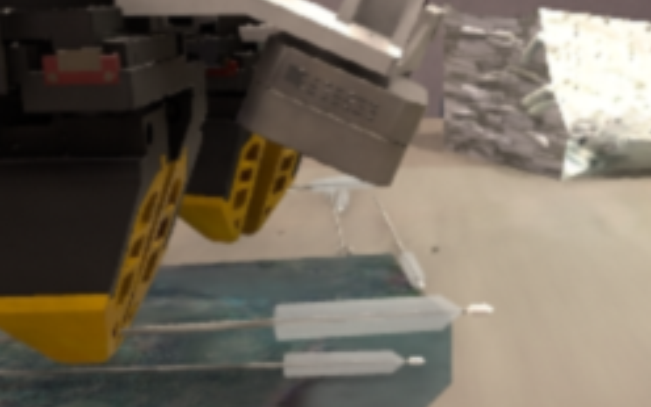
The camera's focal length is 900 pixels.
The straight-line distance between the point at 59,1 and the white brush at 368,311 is 11.2 cm.
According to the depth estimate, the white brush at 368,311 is 25.6 cm from the camera.
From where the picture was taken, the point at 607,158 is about 85.4 cm away.
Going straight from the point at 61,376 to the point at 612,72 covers 62.0 cm.
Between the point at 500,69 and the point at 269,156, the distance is 51.1 cm.
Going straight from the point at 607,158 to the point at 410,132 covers 68.4 cm.
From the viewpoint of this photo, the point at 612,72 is 85.3 cm away.
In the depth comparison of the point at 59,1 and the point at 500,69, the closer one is the point at 59,1.
